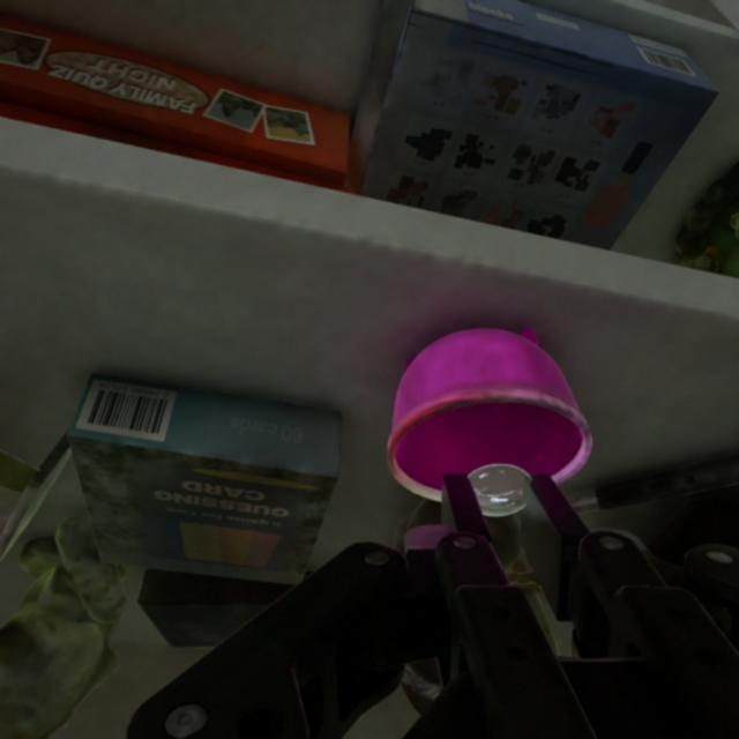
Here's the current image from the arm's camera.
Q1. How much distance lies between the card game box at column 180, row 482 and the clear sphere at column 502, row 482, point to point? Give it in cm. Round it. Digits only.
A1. 11

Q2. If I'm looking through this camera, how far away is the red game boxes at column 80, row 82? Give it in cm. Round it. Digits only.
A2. 36

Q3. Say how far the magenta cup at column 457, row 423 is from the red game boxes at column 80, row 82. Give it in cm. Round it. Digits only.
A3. 31

